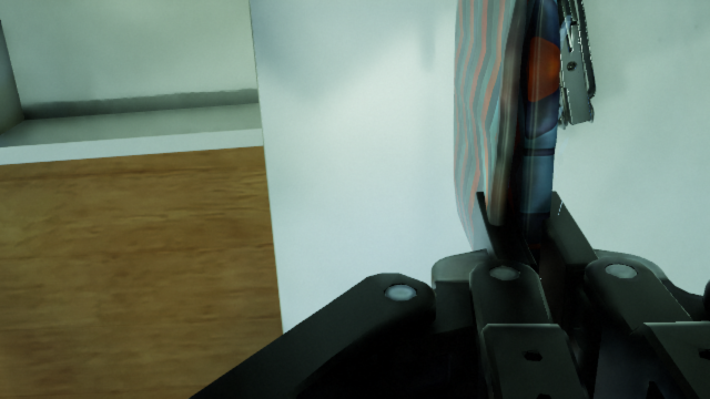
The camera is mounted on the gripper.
Relative to the camera, the surface at <121, 267> sits at a depth of 1.212 metres.
From the viewpoint of this photo, the surface at <531, 191> is 0.148 metres away.
Looking through the camera, the surface at <246, 310> is about 1.241 metres away.
